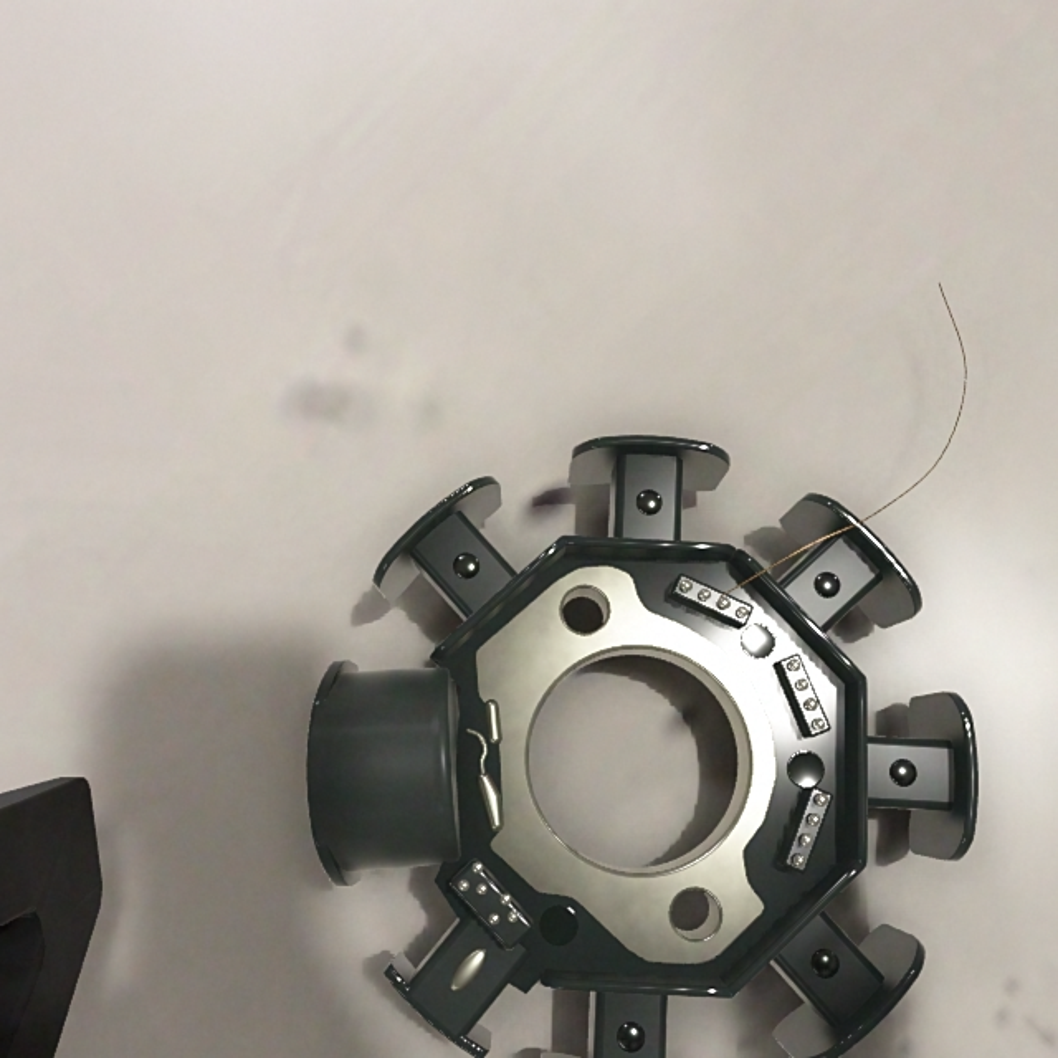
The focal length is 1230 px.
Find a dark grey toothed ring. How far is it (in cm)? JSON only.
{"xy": [594, 931], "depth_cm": 15.7}
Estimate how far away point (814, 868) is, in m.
0.16
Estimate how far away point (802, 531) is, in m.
0.18
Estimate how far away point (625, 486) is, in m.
0.17
